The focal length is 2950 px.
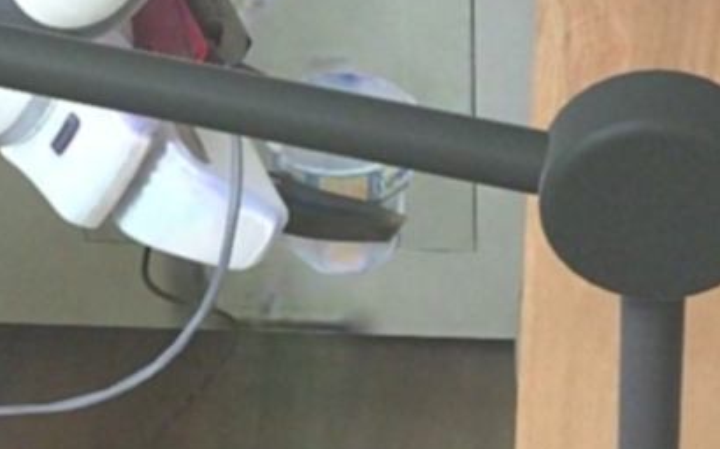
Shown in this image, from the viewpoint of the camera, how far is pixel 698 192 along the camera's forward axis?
827 millimetres

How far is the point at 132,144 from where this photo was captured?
4.473 feet

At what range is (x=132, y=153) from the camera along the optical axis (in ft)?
4.481

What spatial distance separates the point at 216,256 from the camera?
1.406 m

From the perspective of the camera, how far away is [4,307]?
2643 millimetres

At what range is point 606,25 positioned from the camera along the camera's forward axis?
1.466 meters

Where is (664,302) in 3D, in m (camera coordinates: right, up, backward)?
(0.088, -0.022, -0.862)

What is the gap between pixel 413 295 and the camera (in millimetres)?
2596

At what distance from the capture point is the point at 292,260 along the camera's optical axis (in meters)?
2.581

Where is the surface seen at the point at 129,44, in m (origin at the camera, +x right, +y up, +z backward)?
(-0.110, 0.086, -1.403)

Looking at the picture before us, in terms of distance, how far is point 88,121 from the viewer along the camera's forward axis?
137.3cm

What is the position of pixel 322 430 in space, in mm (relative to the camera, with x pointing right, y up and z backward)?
(-33, -181, -2603)
